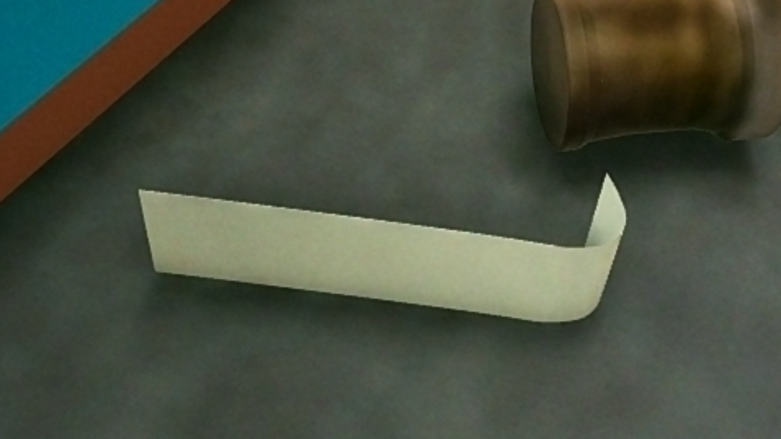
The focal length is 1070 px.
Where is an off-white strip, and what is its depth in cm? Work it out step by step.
Position in the image: (298, 247)
Endpoints: (153, 262), (617, 246)
Apparent size = sqrt((617 - 153)^2 + (262 - 246)^2) = 464 px
Physical size: about 6.5 cm
Depth = focal length * physical size / apparent size = 1070 * 6.5 / 464 = 15.0 cm
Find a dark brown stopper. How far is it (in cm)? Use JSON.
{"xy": [731, 49], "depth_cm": 15.8}
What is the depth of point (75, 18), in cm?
15.0
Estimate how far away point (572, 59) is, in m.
0.154
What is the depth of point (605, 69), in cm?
15.6
